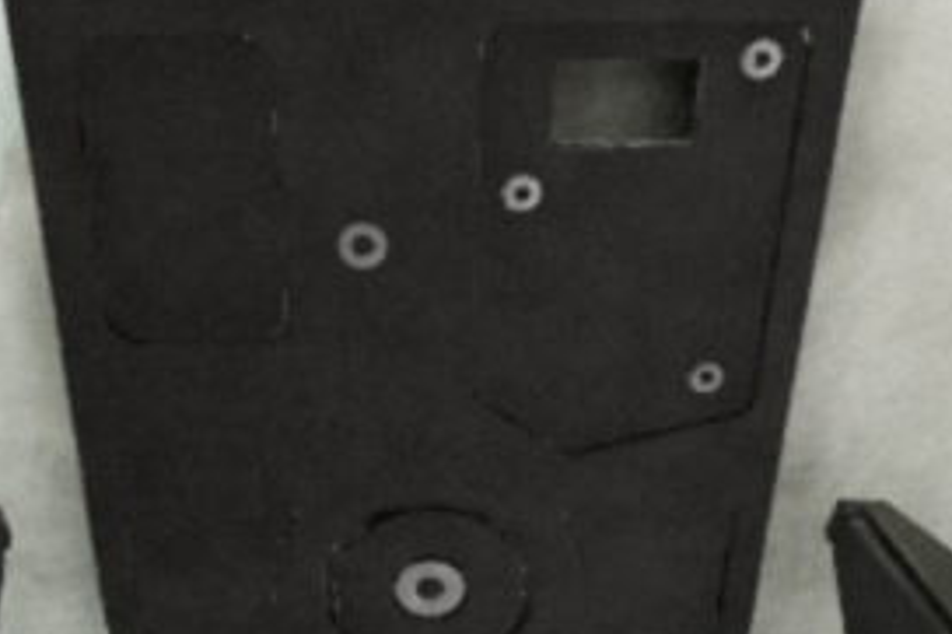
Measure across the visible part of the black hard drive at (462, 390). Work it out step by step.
Physical size ≈ 6.9 cm
Opposite edges: (67, 390), (794, 390)
Size in pixels = 794 - 67 = 727 px
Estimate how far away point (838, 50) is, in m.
0.09
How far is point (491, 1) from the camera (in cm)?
8.8
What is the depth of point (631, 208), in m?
0.10
